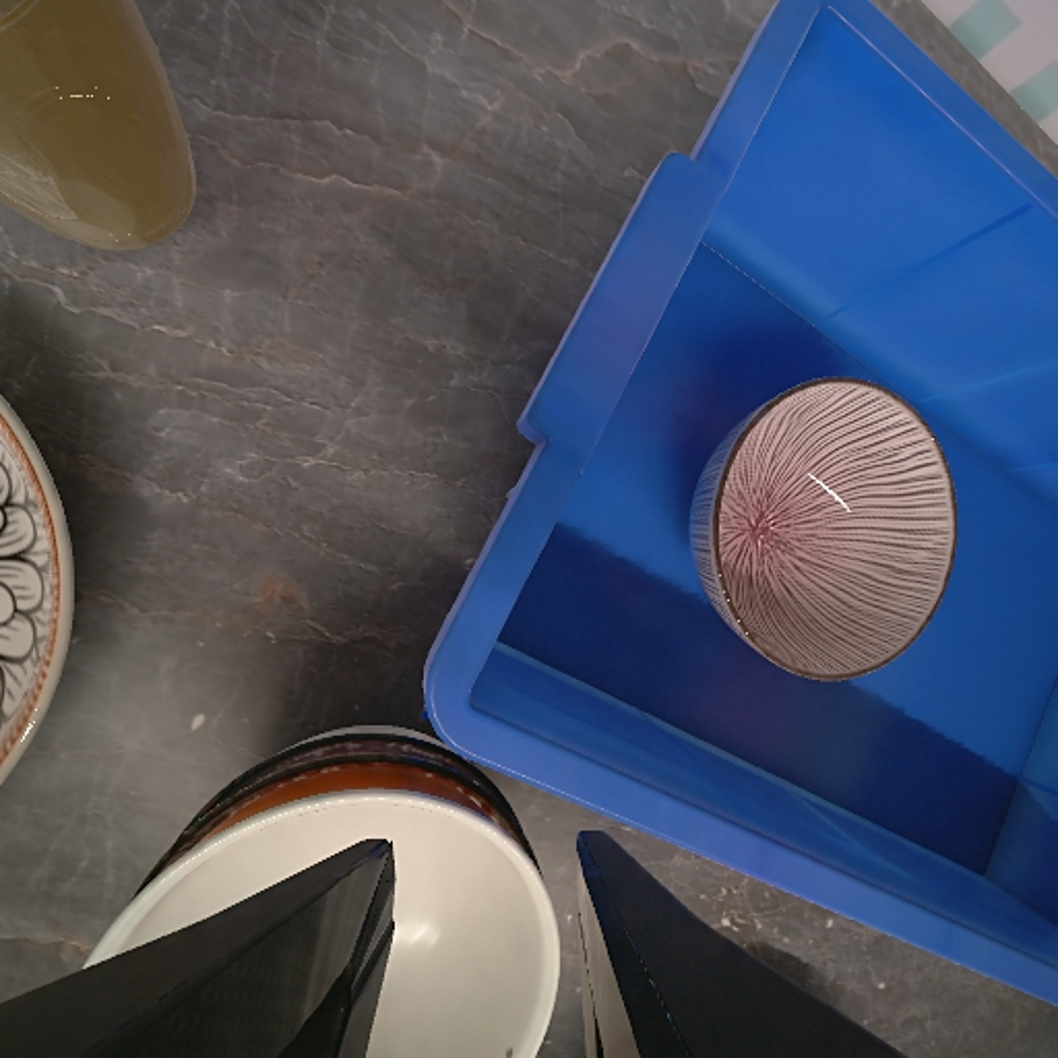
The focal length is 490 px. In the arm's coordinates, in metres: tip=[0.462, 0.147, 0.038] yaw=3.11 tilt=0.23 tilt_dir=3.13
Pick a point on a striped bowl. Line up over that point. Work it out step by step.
Striped bowl: pixel (856, 552)
Spot straight below the gripper: (456, 752)
Error right in the picture ≈ 0.186 m
Error up in the picture ≈ 0.043 m
Picture right, in the arm's axes = (cos(yaw), sin(yaw)) = (cos(3.11), sin(3.11)) = (-1.000, 0.032)
Picture up, in the arm's axes = (-sin(yaw), cos(yaw)) = (-0.032, -1.000)
Move = error right · picture right + error up · picture up = 0.186 · (-1.000, 0.032) + 0.043 · (-0.032, -1.000) = (-0.187, -0.037) m
New position = tip + move = (0.462, 0.147) + (-0.187, -0.037) = (0.275, 0.110) m
Length of the move = √((-0.187)² + (-0.037)²) = 0.191 m
Lined up before the move (within 0.02 m)? 0.191 ≥ 0.02, so no
